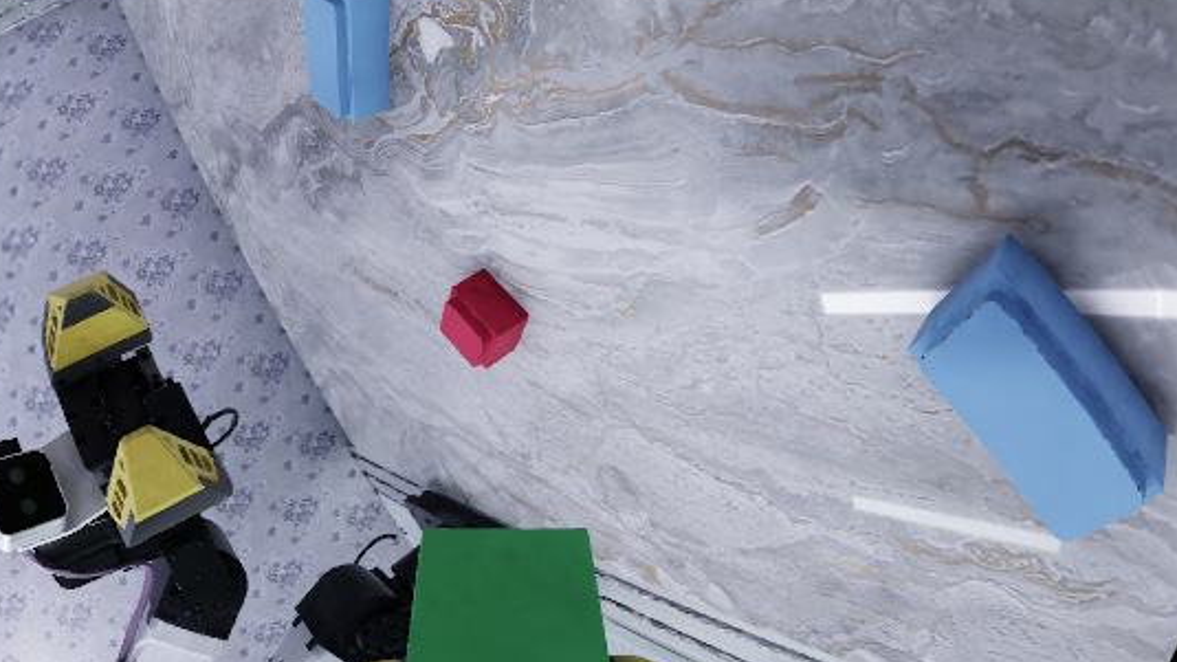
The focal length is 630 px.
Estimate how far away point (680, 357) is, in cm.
21.5
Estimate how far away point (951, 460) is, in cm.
14.3
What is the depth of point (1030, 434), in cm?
9.7
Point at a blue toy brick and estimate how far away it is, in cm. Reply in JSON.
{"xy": [962, 348], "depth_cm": 10.3}
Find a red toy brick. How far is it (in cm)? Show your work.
Location: (482, 328)
Edges: (453, 345), (508, 295)
Apparent size = √((508 − 453)² + (345 − 295)²) = 74 px
Actual size ≈ 3.5 cm
Depth = focal length × actual size / apparent size = 630 × 3.5 / 74 = 29.8 cm
